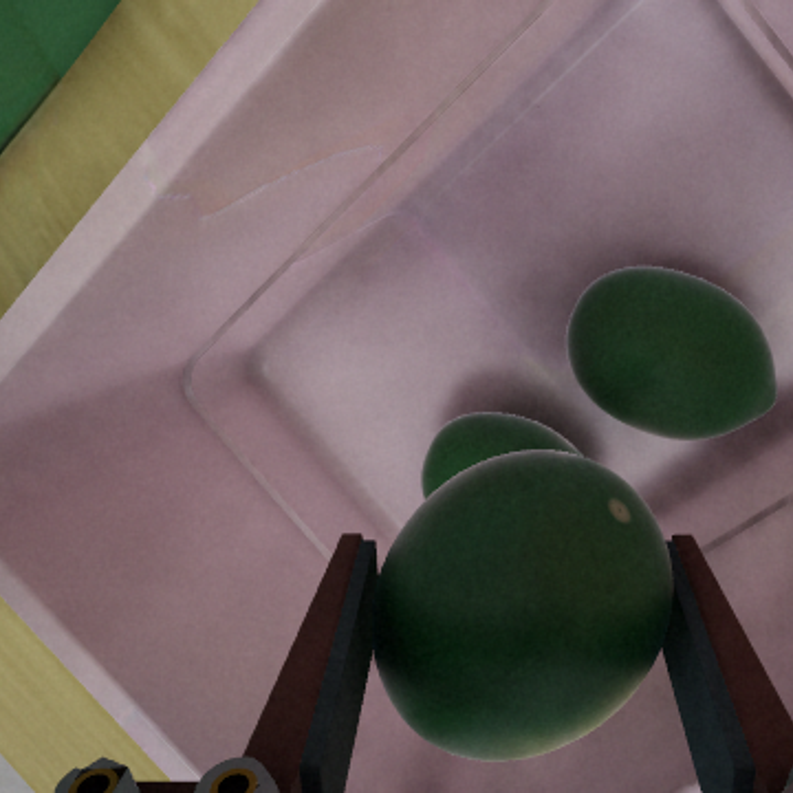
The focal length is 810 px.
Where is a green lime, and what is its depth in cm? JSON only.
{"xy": [534, 567], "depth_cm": 13.6}
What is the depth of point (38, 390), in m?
0.235
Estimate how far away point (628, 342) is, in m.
0.255
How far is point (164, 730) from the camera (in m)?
0.241
